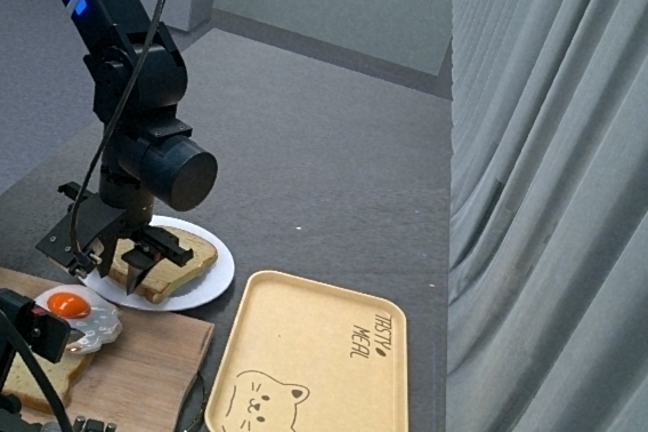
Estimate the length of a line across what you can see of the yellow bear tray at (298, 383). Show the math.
Physical size ≈ 21.9 cm
Opposite edges: (224, 352), (407, 397)
Apparent size = √((407 - 224)² + (397 - 352)²) = 188 px
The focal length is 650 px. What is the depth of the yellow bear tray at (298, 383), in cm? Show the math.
Distance = focal length · physical size / apparent size = 650 · 21.9 / 188 = 75.7 cm
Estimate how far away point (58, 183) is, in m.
0.959
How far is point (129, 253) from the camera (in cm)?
67.6
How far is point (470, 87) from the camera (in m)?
1.551
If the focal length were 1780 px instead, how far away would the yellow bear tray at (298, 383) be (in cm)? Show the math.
Distance = focal length · physical size / apparent size = 1780 · 21.9 / 188 = 207.4 cm
